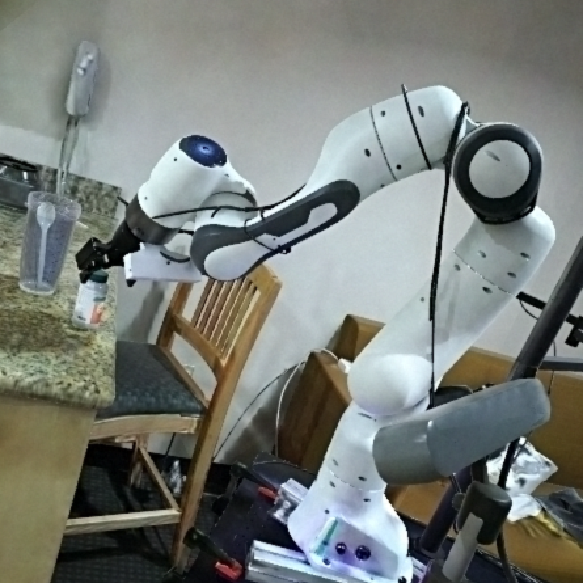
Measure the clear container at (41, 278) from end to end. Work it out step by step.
Actual size: about 20.3 cm
Edge pixels: (25, 292), (57, 195)
Size in the image = sqrt((57 - 25)^2 + (292 - 195)^2) = 102 px
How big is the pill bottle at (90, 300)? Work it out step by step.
Actual size: about 8.9 cm
Edge pixels: (84, 327), (95, 281)
Size in the image = sqrt((95 - 84)^2 + (327 - 281)^2) = 47 px
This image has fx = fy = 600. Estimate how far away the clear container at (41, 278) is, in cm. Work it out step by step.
Distance from the camera = focal length * actual size / size in the image = 600 * 20.3 / 102 = 119.4 cm
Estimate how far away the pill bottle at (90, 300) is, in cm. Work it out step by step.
Distance from the camera = focal length * actual size / size in the image = 600 * 8.9 / 47 = 113.6 cm
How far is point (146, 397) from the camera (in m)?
1.672
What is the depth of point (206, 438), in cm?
177.5
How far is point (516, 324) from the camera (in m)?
2.495
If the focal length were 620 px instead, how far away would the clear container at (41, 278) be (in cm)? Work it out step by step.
Distance from the camera = focal length * actual size / size in the image = 620 * 20.3 / 102 = 123.4 cm
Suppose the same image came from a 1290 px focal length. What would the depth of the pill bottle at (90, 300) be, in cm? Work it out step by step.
Distance from the camera = focal length * actual size / size in the image = 1290 * 8.9 / 47 = 244.3 cm
